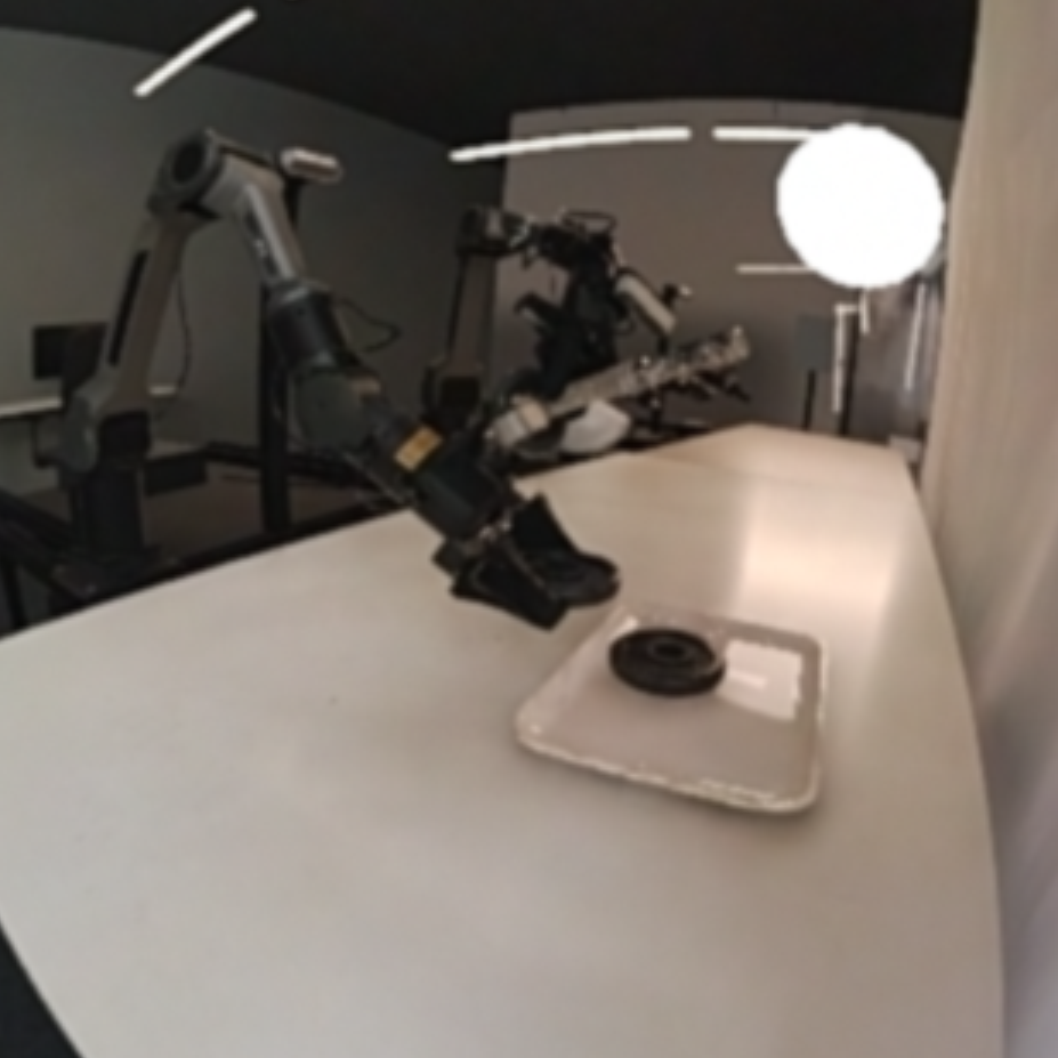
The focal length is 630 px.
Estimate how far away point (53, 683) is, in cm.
35.1
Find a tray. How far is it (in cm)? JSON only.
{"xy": [737, 744], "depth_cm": 39.2}
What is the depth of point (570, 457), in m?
1.633
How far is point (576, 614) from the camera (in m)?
0.589
